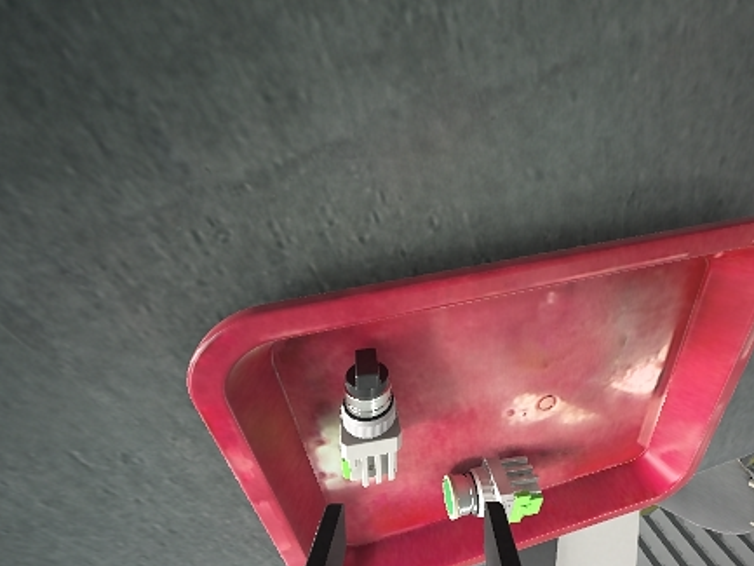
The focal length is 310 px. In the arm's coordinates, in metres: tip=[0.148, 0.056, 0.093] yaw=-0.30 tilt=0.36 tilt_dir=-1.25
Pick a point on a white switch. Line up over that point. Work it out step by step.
White switch: at (363, 389)
Going straight down, the gripper lands at: (395, 406)
Gap right in the picture ≈ -0.015 m
Gap up in the picture ≈ 0.022 m
Picture right, in the arm's axes = (cos(yaw), sin(yaw)) = (cos(-0.30), sin(-0.30)) = (0.955, -0.296)
Picture up, in the arm's axes = (-sin(yaw), cos(yaw)) = (0.296, 0.955)
Move = gap right × picture right + gap up × picture up = -0.015 × (0.955, -0.296) + 0.022 × (0.296, 0.955) = (-0.008, 0.025) m
Goal = tip + move = (0.148, 0.056) + (-0.008, 0.025) = (0.140, 0.081) m
Distance to move = √((-0.008)² + 0.025²) = 0.026 m
Lined up already (within 0.02 m)? 0.026 ≥ 0.02, so no
